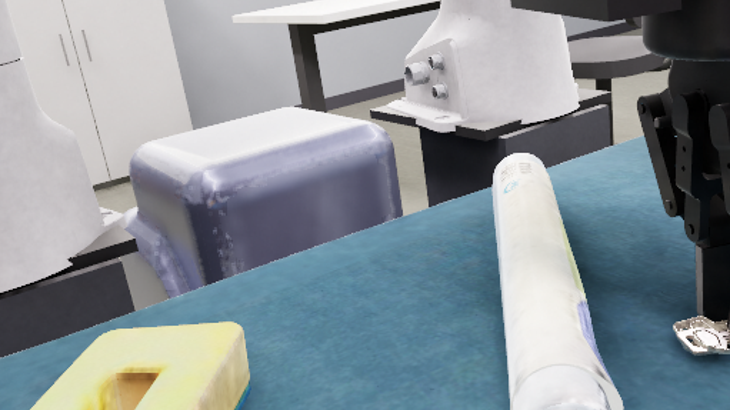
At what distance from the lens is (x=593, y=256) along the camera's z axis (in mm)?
439

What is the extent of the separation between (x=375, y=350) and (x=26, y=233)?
0.282 meters

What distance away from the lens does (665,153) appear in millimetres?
356

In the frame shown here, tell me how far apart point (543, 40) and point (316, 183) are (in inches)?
10.19

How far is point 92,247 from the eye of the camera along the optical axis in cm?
56.0

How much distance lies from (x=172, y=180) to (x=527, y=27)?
0.355 metres

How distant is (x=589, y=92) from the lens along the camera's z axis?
31.89 inches

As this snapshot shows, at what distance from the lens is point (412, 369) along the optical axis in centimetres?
35.2

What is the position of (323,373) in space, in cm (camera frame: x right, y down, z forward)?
(-1.9, 7.8, 36.0)

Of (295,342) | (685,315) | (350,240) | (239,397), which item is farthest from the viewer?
(350,240)

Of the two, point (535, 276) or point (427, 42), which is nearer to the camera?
point (535, 276)

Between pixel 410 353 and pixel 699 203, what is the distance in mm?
146

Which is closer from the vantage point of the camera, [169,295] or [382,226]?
[382,226]

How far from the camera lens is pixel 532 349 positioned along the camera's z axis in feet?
0.927

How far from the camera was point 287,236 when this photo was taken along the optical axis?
0.678 meters

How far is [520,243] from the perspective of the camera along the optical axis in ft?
1.237

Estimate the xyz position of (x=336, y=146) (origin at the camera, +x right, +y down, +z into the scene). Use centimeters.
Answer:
(-2.5, -5.2, 69.6)

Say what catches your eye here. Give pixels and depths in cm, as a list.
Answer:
- long white cylinder [546, 363]: 26.9 cm
- silver keys [700, 332]: 33.2 cm
